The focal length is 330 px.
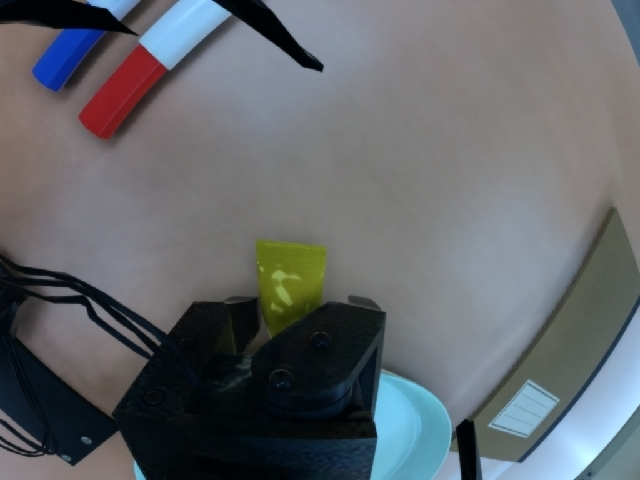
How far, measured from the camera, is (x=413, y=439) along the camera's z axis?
17.8 cm

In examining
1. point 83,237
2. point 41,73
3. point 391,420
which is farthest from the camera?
point 391,420

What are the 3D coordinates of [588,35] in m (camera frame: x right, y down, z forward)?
(0.174, -0.132, 0.133)

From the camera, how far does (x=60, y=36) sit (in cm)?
7.7

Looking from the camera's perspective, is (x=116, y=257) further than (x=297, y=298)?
Yes

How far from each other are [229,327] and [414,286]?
104 millimetres

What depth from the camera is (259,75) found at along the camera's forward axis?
0.366 feet

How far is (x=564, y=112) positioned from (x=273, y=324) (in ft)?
0.620

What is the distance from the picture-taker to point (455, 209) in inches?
5.62

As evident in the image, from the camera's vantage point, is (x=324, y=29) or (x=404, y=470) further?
(x=404, y=470)

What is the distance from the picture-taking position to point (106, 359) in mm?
128

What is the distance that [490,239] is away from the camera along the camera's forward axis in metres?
0.152

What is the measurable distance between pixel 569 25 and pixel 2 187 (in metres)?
0.314

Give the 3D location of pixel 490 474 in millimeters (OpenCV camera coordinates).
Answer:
(165, 227, 231)

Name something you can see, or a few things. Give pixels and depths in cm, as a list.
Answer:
- red capped pen (164, 39): 8.6 cm

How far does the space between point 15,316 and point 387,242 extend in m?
0.165

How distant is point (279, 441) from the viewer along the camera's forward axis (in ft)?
0.119

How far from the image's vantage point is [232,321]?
3.36 inches
